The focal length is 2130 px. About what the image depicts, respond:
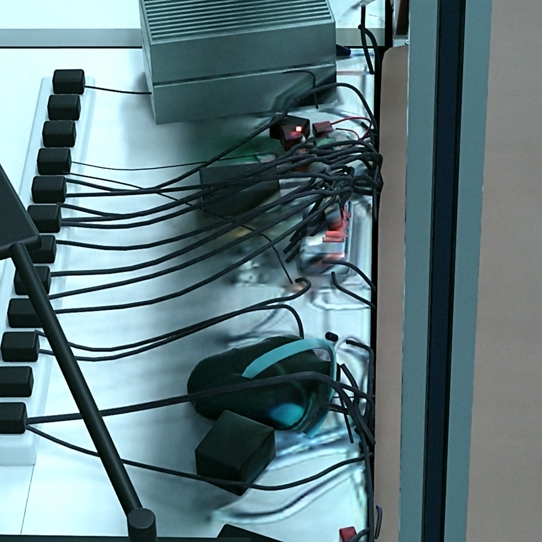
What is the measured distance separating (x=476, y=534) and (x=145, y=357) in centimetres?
38.8

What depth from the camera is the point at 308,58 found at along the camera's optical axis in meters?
2.318

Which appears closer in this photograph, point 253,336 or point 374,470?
point 374,470

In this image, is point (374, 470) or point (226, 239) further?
point (226, 239)

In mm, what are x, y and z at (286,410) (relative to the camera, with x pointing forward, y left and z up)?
(1953, -14, -128)

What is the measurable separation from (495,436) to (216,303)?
329 mm

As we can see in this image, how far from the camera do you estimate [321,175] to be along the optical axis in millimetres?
2133

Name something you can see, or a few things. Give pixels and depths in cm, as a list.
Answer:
- black cables (372,412): 194.8 cm

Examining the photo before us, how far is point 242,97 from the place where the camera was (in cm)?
233.5

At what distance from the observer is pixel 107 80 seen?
2416mm

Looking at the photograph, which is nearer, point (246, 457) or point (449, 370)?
point (449, 370)

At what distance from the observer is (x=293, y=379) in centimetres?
190.6

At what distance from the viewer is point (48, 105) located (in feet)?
7.528

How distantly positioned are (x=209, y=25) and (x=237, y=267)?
29.3 centimetres

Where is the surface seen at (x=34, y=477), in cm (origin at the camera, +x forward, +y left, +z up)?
(193.6, 21.5, -18.8)

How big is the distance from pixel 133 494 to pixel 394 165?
3.254 ft

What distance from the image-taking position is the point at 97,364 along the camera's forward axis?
2.050 meters

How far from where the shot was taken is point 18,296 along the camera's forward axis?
6.842 ft
